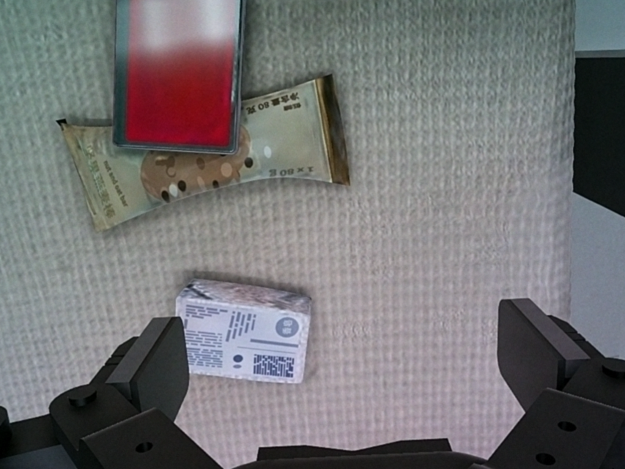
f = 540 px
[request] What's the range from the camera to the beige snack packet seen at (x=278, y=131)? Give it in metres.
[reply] 0.354 metres
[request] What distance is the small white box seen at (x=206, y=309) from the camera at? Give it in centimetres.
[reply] 38.7 centimetres
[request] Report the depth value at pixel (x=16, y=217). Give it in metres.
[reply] 0.400 metres
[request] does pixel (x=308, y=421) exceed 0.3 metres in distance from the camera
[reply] Yes
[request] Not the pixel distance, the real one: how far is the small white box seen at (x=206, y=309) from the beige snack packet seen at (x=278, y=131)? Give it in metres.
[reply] 0.135 metres
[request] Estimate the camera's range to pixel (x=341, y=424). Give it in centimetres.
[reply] 45.9 centimetres
